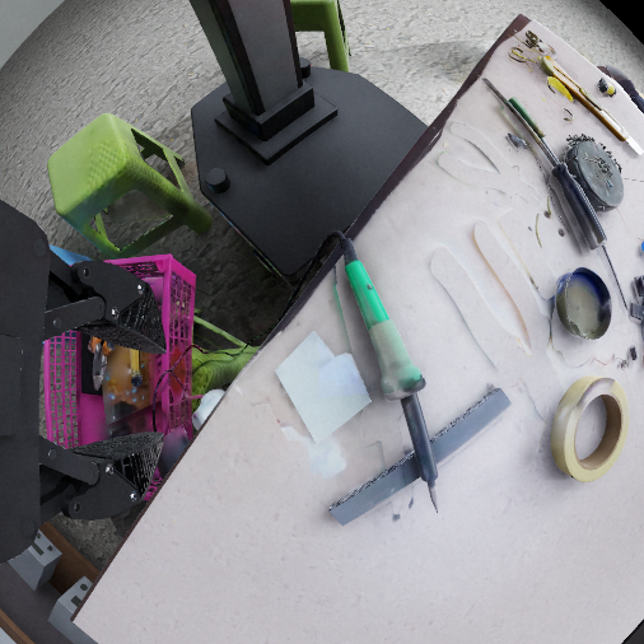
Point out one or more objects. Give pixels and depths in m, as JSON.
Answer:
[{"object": "soldering iron", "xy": [382, 334], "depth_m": 0.237}, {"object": "dark blue-grey strip", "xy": [391, 476], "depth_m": 0.240}, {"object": "green plastic stool", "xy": [92, 153], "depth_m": 0.658}, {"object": "pale note paper", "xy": [336, 393], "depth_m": 0.255}]

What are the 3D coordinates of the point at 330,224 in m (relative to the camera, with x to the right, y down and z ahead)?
(0.023, -0.229, 0.777)

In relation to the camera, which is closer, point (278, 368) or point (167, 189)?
point (278, 368)

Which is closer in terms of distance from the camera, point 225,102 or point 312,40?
point 225,102

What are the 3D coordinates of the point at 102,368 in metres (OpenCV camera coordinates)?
(-0.414, 0.079, 0.542)

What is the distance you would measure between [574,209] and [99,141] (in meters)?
0.96

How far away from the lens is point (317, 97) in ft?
2.53

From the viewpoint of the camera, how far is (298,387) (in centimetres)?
25.5

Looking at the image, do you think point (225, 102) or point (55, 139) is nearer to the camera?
point (225, 102)

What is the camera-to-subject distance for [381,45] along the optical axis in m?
1.15

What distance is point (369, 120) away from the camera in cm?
79.7

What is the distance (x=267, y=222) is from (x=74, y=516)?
76.7cm

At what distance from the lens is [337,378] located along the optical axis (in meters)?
0.26

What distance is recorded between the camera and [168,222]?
93.8 centimetres

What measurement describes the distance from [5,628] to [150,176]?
1441 mm

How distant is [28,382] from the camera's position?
5.4cm

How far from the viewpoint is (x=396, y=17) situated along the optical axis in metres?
1.16

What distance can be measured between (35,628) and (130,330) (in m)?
1.61
